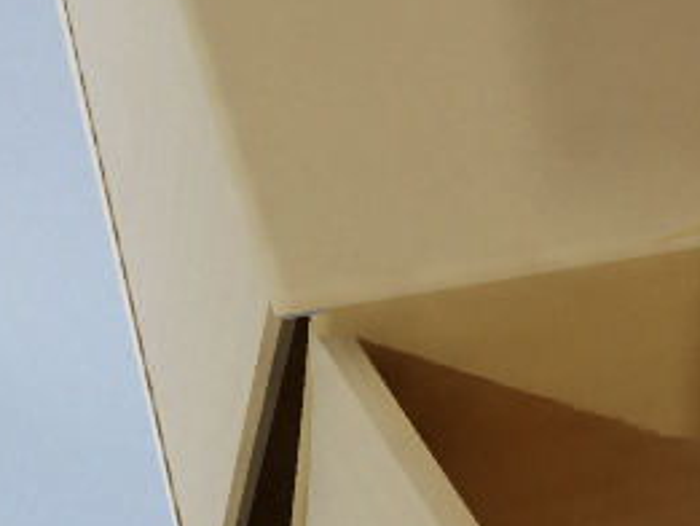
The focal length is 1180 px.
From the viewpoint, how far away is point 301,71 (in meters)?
0.095

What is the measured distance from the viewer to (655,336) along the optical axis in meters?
0.096

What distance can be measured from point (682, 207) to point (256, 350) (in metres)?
0.033

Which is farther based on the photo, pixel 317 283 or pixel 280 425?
pixel 280 425

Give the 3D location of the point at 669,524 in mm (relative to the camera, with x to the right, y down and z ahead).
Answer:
(33, 27, 123)

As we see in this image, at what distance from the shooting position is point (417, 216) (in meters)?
0.086

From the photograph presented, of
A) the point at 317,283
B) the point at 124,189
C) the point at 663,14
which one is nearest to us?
the point at 317,283

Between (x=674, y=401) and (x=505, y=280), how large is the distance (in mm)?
28

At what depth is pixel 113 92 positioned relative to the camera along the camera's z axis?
5.63 inches

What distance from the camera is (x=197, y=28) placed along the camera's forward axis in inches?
3.86

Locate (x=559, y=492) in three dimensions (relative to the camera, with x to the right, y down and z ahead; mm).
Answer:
(19, 21, 110)

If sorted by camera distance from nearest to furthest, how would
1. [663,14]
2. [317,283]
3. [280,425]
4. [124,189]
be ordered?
[317,283]
[663,14]
[124,189]
[280,425]

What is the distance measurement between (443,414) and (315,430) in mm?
11

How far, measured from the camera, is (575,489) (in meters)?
0.111

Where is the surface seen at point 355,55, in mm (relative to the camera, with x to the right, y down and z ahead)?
(0, -17, 97)

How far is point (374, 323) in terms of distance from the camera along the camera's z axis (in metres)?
0.084

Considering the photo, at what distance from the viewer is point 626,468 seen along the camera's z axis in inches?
4.36

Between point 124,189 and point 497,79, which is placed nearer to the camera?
point 497,79

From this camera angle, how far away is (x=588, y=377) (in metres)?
0.097

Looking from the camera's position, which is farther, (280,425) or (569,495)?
(280,425)

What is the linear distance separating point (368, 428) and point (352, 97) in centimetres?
2.8
